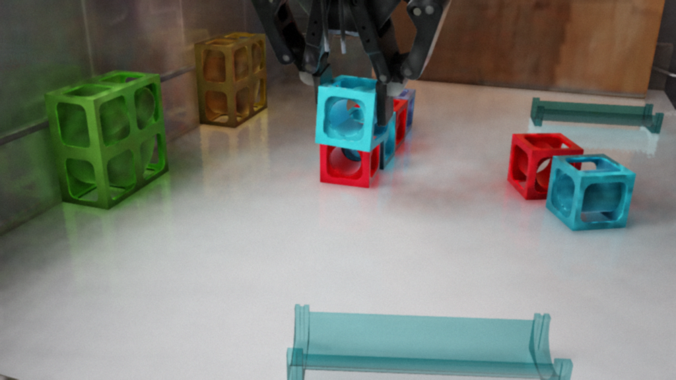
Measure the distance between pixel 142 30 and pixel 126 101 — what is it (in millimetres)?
142

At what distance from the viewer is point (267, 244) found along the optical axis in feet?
1.478

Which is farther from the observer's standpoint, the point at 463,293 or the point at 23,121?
the point at 23,121

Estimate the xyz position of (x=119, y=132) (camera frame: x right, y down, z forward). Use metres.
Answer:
(-0.175, -0.046, 0.499)

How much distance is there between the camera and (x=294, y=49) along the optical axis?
1.498 ft

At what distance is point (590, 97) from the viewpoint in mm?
850

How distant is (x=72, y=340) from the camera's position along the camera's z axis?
0.345 m

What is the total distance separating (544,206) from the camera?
1.709ft

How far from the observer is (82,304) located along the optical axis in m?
0.377

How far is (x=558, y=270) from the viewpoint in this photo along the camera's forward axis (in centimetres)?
42.5

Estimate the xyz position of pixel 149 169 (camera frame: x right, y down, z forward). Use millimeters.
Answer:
(-173, -19, 576)

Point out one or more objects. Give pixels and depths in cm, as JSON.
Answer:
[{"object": "red cube", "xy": [529, 161], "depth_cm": 51.8}, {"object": "amber-brown block", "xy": [243, 69], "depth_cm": 69.8}, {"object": "turquoise cube", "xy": [340, 122], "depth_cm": 48.7}, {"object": "green block", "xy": [111, 121], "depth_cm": 48.7}]

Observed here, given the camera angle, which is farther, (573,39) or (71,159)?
(573,39)

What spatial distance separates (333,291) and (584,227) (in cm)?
21.1

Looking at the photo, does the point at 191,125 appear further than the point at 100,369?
Yes

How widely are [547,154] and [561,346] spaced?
8.23 inches

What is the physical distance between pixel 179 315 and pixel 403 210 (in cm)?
21.0

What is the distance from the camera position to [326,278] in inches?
16.13
